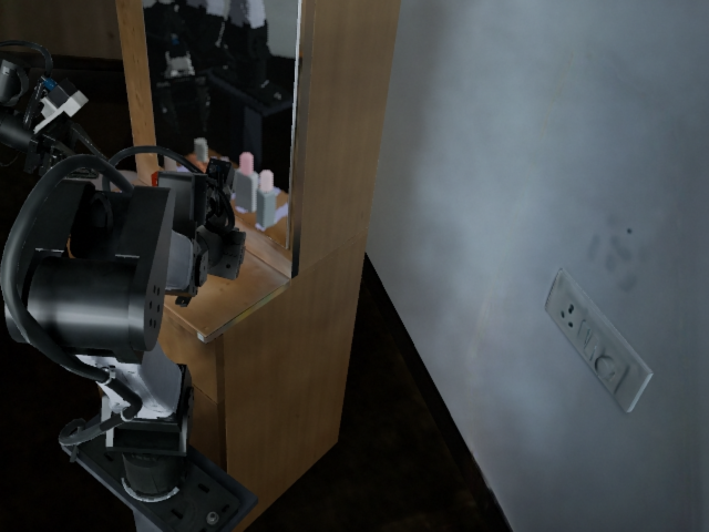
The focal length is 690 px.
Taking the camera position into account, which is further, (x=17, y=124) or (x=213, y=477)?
(x=17, y=124)

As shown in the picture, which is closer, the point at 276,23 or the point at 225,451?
the point at 276,23

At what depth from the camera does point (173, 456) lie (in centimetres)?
71.8

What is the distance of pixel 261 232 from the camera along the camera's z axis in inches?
40.99

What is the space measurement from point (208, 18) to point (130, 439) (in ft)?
1.770

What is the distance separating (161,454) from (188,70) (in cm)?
54.4

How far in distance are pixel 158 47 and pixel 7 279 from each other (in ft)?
2.218

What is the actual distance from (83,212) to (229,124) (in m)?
0.492

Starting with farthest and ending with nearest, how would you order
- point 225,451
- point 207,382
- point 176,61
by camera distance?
point 225,451 > point 207,382 > point 176,61

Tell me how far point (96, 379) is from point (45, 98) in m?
0.656

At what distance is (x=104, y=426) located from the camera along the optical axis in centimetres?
61.1

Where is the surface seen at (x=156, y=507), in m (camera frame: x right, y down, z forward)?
(-0.214, 0.260, 0.734)

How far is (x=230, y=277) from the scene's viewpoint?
2.888 ft

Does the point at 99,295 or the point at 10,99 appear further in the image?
the point at 10,99

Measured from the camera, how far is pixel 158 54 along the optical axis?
1000 mm

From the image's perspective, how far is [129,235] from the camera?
0.474m

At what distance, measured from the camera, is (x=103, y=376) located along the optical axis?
1.655ft

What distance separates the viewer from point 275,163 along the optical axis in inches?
37.18

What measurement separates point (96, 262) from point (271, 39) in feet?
1.529

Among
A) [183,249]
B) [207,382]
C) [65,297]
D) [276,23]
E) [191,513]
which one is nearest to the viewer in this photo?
[65,297]

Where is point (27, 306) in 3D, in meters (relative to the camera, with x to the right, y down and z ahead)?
(-0.219, 0.027, 0.454)

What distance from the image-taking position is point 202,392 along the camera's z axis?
3.558ft

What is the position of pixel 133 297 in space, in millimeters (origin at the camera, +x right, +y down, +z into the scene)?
(-146, 21, 449)
